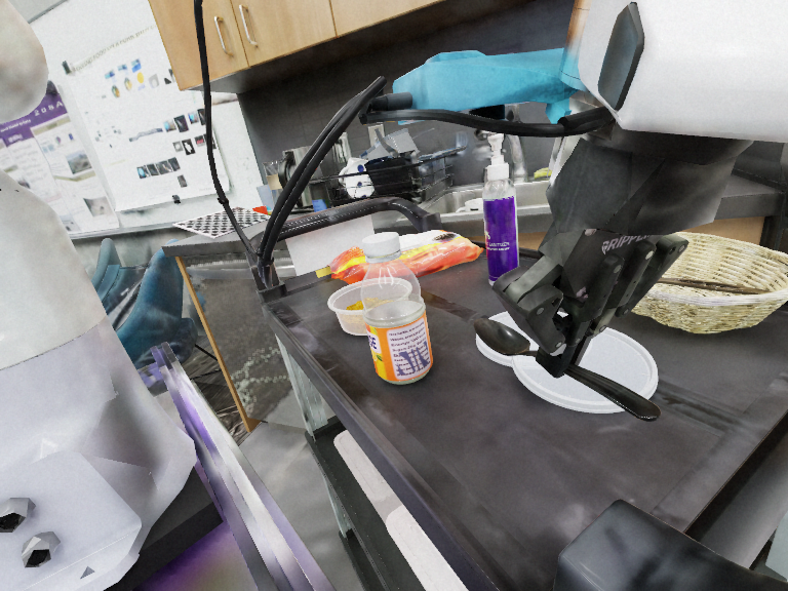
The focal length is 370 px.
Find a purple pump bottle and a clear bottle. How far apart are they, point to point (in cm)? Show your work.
Purple pump bottle: pixel (505, 199), depth ≈ 49.3 cm
Clear bottle: pixel (406, 331), depth ≈ 34.2 cm
Offset across the image ≈ 21.4 cm
Depth offset = 49.3 - 34.2 = 15.1 cm
Total distance = √(offset across the image² + depth offset²) = √(21.4² + 15.1²) = 26.2 cm
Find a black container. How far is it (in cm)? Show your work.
Pixel: (373, 165)
Edges: (365, 167), (416, 156)
Size in pixels = √((416 - 365)² + (167 - 156)²) = 52 px
Real size ≈ 17.0 cm
Distance from the camera = focal length · real size / size in pixels = 370 · 17.0 / 52 = 121.0 cm
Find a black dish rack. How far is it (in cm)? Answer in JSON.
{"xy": [417, 199], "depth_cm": 114.4}
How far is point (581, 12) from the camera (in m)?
0.135
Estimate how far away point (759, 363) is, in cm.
31.0
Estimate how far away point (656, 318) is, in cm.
37.4
